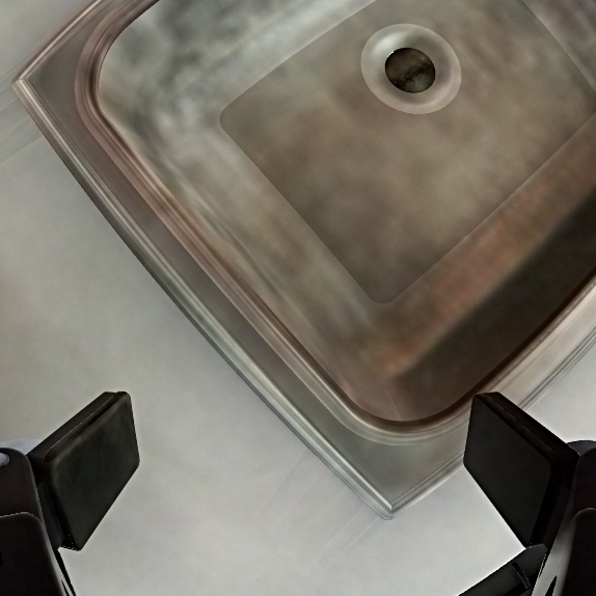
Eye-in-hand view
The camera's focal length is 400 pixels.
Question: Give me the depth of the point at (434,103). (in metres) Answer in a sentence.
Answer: From the viewpoint of this photo, the point at (434,103) is 0.297 metres away.

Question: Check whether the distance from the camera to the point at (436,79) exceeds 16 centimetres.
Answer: Yes.

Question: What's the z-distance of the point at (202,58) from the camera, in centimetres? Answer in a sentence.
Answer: In this image, the depth of the point at (202,58) is roughly 26.9 centimetres.

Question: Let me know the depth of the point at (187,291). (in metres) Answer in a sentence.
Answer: The distance from the camera to the point at (187,291) is 0.200 metres.

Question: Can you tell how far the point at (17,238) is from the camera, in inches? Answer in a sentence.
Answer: The estimated depth of the point at (17,238) from the camera is 7.8 inches.

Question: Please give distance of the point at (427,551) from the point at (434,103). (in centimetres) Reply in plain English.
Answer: Straight-line distance, the point at (427,551) to the point at (434,103): 34.3 centimetres.

